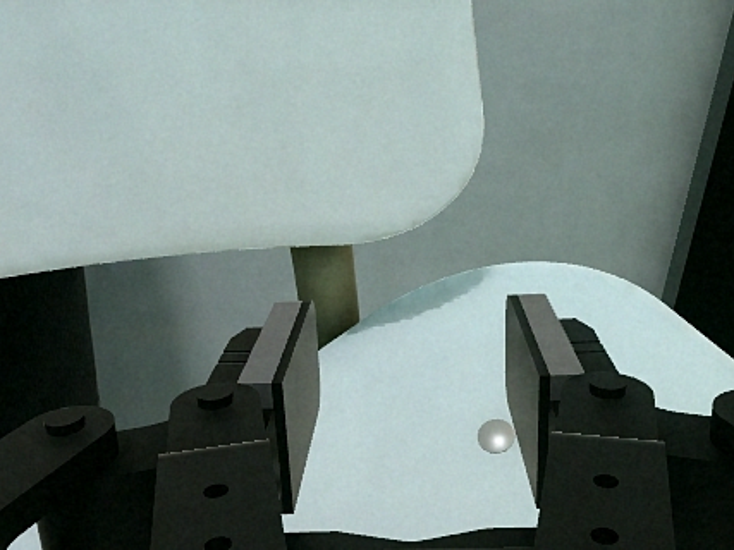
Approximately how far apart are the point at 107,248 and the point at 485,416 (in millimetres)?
121

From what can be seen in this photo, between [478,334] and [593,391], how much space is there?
16.6cm

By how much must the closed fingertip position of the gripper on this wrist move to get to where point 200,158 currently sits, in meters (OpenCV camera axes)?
(-0.054, -0.047, 0.082)

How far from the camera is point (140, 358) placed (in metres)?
0.726

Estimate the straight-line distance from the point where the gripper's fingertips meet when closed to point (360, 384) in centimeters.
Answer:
12.2

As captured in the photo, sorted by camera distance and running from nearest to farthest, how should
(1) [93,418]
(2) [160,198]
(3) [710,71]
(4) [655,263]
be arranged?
(1) [93,418], (2) [160,198], (3) [710,71], (4) [655,263]

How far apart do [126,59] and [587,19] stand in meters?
0.422

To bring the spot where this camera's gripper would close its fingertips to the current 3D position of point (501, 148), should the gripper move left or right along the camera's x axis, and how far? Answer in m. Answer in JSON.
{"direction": "right", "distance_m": 0.090}

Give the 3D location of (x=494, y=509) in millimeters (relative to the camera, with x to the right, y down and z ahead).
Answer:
(36, 66, 239)

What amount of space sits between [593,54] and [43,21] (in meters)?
0.446

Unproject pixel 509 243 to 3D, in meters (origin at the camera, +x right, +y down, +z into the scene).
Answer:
(0.111, -0.025, 0.659)

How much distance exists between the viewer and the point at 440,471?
250 mm

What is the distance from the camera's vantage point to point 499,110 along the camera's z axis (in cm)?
60.3

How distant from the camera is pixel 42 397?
0.427 m

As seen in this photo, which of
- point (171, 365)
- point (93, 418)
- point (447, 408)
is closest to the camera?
point (93, 418)

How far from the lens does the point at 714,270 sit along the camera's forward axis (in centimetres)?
58.8

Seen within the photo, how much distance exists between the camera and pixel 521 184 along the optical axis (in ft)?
2.077

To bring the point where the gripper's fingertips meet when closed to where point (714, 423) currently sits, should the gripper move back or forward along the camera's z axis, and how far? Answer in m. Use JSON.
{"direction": "back", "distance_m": 0.048}

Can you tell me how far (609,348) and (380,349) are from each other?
2.88 inches

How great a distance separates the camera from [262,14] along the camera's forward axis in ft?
0.744

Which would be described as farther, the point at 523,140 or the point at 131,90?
the point at 523,140

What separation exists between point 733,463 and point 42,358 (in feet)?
1.247

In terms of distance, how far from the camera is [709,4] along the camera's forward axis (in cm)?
56.1

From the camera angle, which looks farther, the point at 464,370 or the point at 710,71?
the point at 710,71

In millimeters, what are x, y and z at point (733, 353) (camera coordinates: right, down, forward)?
(271, 58, 621)

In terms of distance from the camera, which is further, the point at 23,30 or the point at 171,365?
the point at 171,365

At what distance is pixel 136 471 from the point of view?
109 millimetres
